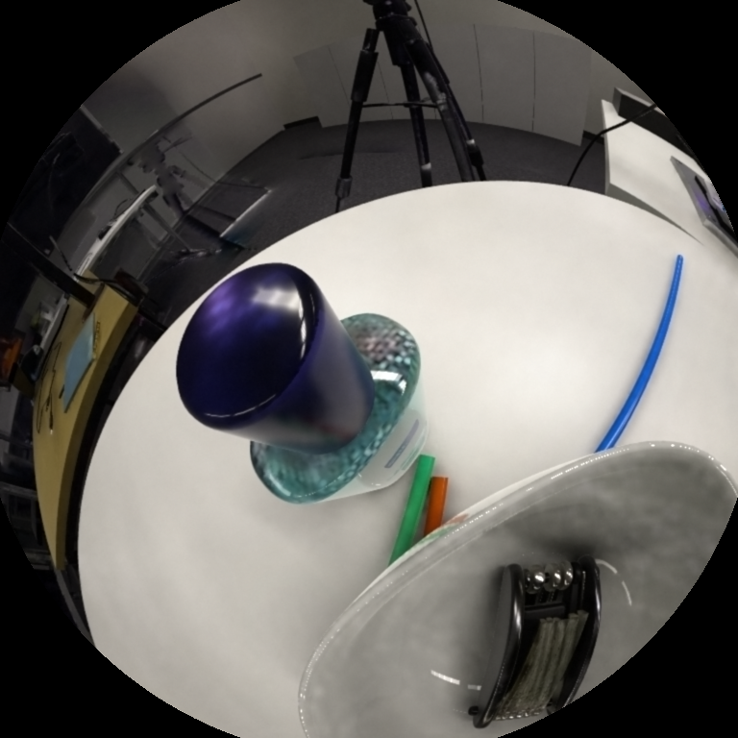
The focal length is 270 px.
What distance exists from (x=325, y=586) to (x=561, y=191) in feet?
1.19

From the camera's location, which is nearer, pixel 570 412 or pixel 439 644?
pixel 439 644

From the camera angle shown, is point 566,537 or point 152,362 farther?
point 152,362

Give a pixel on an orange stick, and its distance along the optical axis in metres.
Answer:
(433, 513), 0.107 metres

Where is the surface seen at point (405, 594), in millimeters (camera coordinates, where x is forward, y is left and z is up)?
(73, -13, -82)

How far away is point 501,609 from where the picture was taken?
71mm

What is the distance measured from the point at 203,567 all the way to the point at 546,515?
0.20 meters

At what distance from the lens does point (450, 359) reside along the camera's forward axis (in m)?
0.14

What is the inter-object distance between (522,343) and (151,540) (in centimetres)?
31.1

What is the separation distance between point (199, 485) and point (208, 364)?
0.576 feet

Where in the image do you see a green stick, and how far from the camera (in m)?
(426,474), 0.116 m

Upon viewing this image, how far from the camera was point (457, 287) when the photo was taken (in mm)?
158

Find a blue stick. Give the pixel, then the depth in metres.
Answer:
(652, 359), 0.099 metres

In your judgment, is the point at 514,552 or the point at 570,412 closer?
the point at 514,552

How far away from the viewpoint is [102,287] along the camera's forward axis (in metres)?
0.40

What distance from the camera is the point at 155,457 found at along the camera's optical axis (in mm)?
167

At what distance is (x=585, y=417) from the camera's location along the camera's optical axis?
0.360 ft

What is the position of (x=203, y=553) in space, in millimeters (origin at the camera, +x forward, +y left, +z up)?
(128, 113, -126)

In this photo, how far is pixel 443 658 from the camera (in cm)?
6.9

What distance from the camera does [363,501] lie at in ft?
0.41
